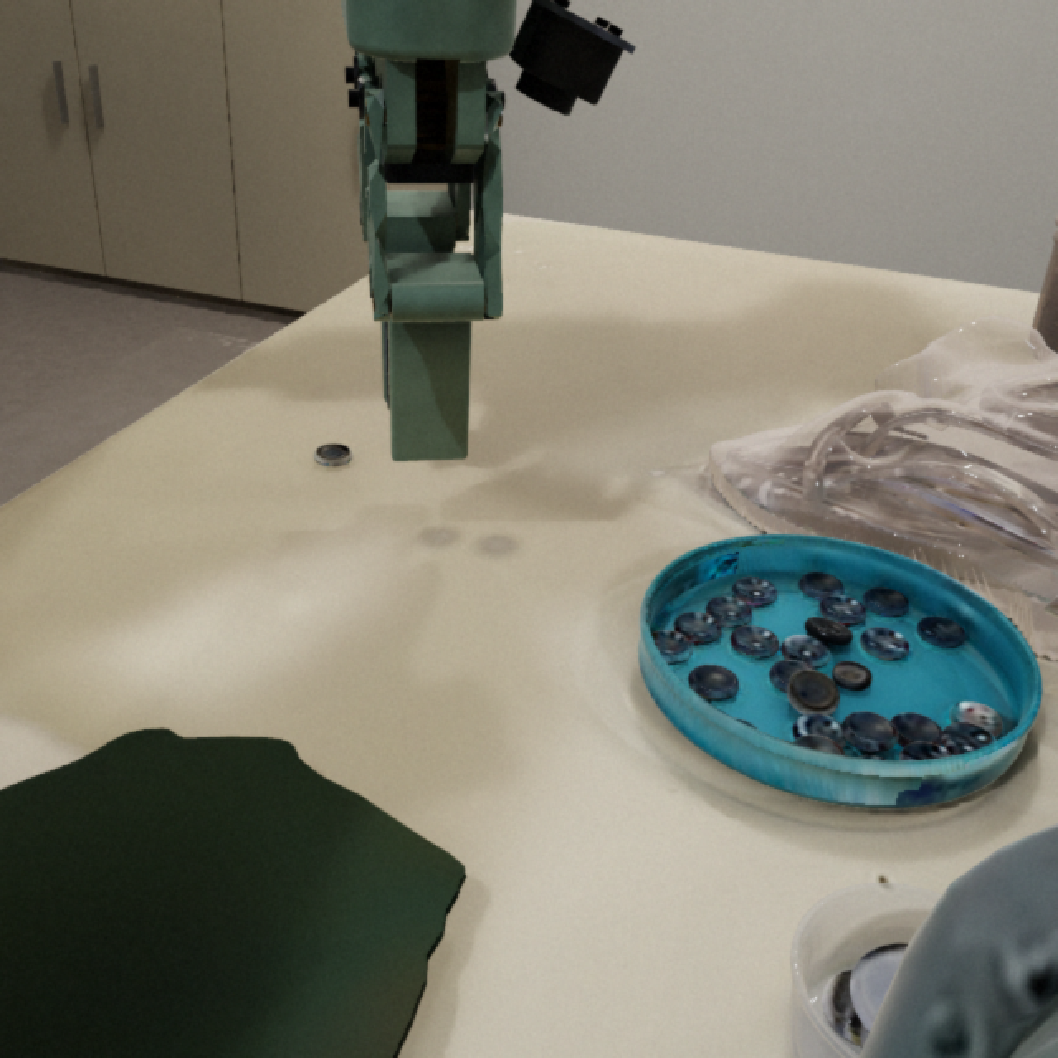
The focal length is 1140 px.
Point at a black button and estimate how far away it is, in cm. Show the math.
Position in the image: (814, 691)
Endpoints: (785, 690), (839, 694)
Span in the image = √((839 - 785)² + (694 - 690)²) = 54 px
True span ≈ 1.4 cm
Distance = focal length × true span / span in the image = 1140 × 1.4 / 54 = 29.6 cm
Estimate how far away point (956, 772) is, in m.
0.260
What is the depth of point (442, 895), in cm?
21.8
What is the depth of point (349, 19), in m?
0.266
